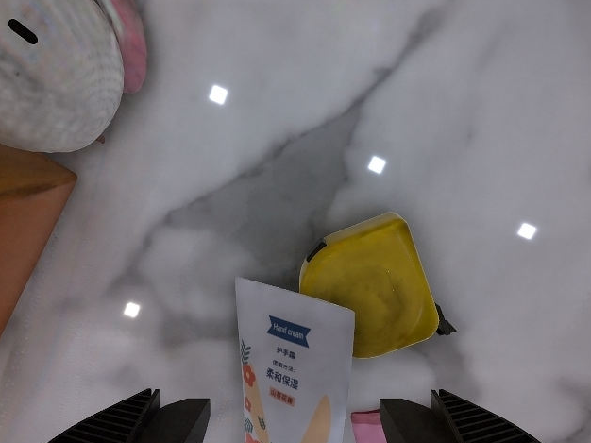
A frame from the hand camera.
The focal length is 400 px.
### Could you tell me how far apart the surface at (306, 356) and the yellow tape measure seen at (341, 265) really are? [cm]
Approximately 3.7 cm

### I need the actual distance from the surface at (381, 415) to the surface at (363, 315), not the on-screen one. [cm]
Approximately 3.7 cm

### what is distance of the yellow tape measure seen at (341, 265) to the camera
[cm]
Approximately 15.1 cm

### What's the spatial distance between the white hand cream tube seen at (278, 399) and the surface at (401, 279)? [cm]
Approximately 6.7 cm

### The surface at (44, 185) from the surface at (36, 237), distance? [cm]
Approximately 2.8 cm

